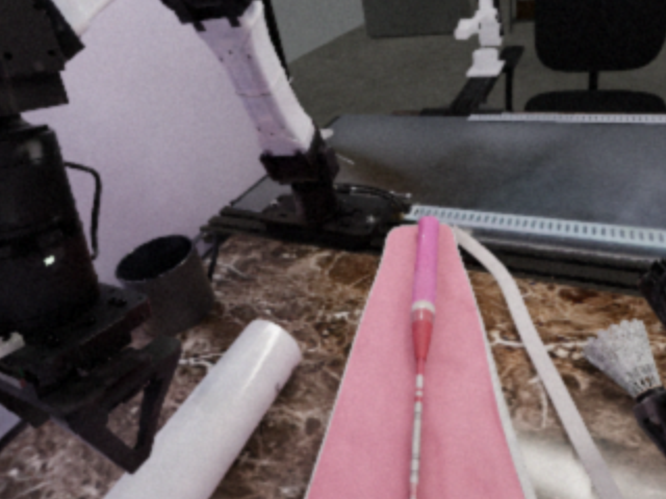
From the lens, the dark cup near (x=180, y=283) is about 563mm away.
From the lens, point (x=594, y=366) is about 426mm away.
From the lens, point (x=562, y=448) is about 382mm away.
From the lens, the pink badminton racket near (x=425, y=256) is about 517mm away.
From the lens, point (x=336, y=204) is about 669mm away.
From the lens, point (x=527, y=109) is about 1574mm away.
